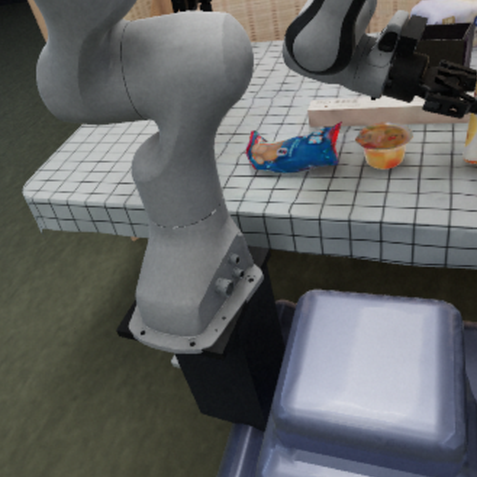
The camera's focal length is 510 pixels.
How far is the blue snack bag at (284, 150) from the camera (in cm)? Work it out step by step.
Actual span ≈ 16.6 cm
Endpoints: (246, 154), (334, 145)
Span in the image = sqrt((334 - 246)^2 + (154 - 145)^2) = 88 px
Distance = focal length * actual span / span in the image = 510 * 16.6 / 88 = 96.2 cm
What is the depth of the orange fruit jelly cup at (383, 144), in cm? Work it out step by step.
Actual span ≈ 8.6 cm
Endpoints: (365, 154), (410, 130)
Span in the image = sqrt((410 - 365)^2 + (154 - 130)^2) = 51 px
Distance = focal length * actual span / span in the image = 510 * 8.6 / 51 = 86.0 cm
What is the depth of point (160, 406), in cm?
147.4
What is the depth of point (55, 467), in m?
1.406
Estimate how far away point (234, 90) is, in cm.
53.9
